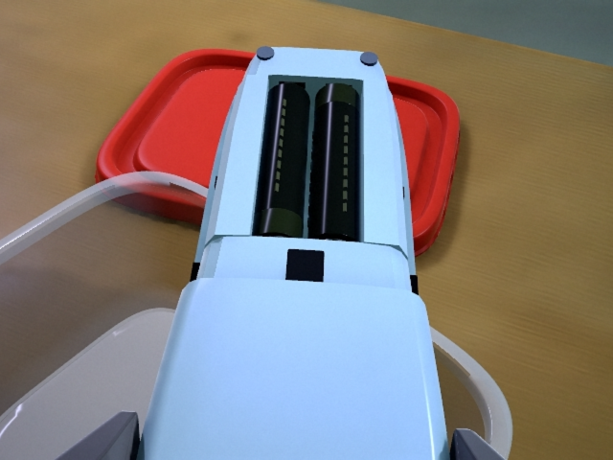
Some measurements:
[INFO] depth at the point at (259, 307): 12 centimeters
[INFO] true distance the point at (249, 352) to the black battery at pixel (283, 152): 5 centimeters
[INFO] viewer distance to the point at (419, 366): 11 centimeters
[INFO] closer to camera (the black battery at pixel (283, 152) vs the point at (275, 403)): the point at (275, 403)
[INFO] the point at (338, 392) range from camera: 11 centimeters
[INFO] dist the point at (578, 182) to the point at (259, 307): 23 centimeters
